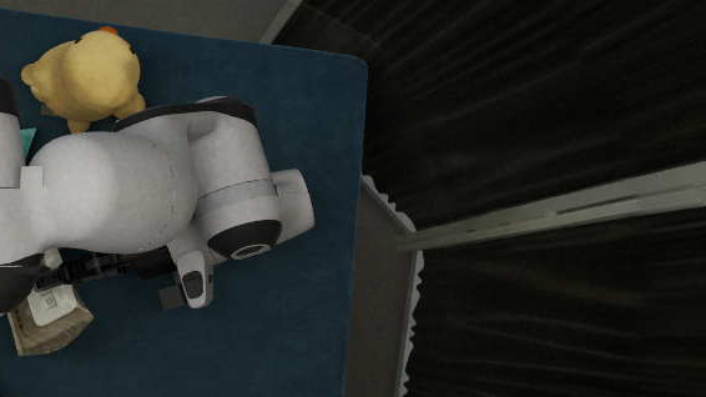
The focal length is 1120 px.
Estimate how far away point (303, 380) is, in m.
1.524
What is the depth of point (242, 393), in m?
1.505
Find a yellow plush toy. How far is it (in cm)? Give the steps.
Location: (104, 88)
Edges: (68, 42), (101, 118)
Size in pixels = √((101 − 68)² + (118 − 42)²) = 83 px
Real size ≈ 10.4 cm
Depth = focal length × real size ÷ size in pixels = 1120 × 10.4 ÷ 83 = 140.3 cm
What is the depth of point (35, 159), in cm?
94.9
